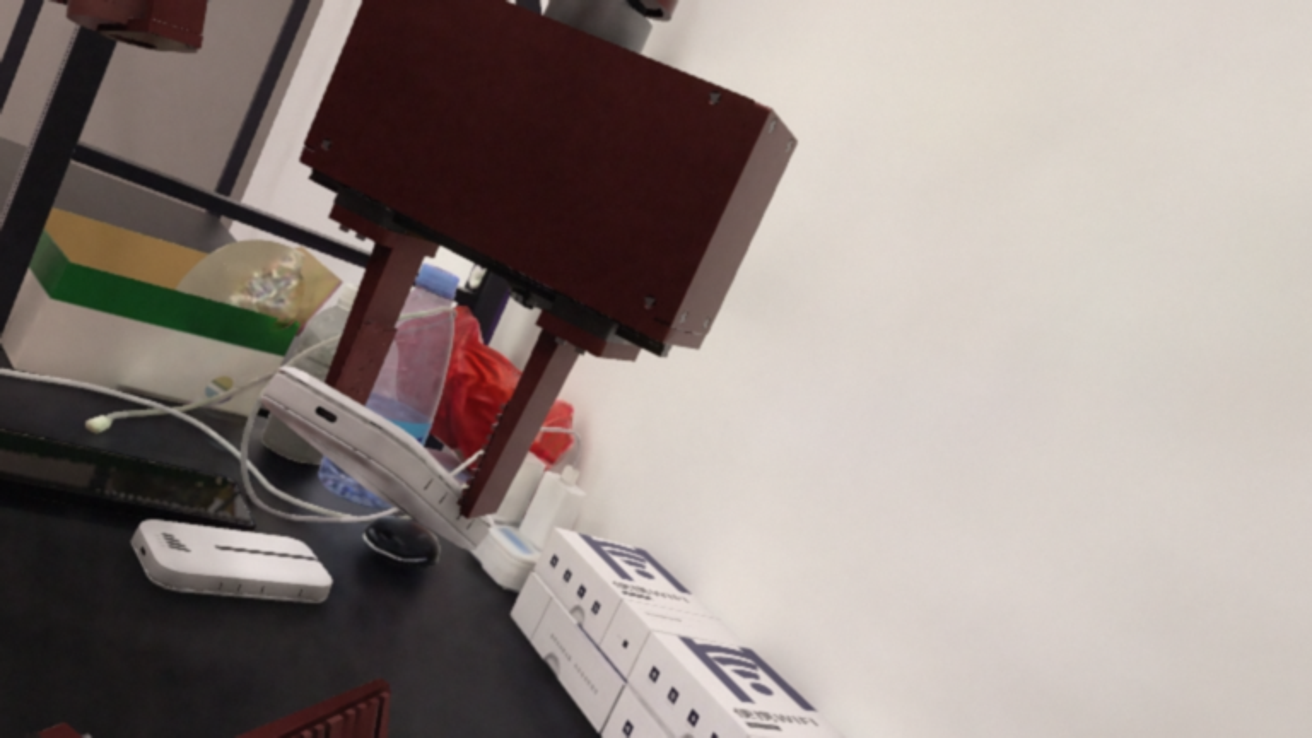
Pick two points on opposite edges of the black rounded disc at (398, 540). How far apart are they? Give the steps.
True size ≈ 5.5 cm
Opposite edges: (369, 526), (438, 561)
Apparent size = √((438 - 369)² + (561 - 526)²) = 77 px
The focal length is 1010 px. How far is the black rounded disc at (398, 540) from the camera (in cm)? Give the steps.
Distance from the camera = focal length · true size / apparent size = 1010 · 5.5 / 77 = 72.1 cm
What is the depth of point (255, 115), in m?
1.88
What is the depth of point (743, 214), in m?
0.34
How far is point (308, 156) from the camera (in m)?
0.38
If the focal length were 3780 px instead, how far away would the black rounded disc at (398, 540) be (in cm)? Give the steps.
Distance from the camera = focal length · true size / apparent size = 3780 · 5.5 / 77 = 270.0 cm
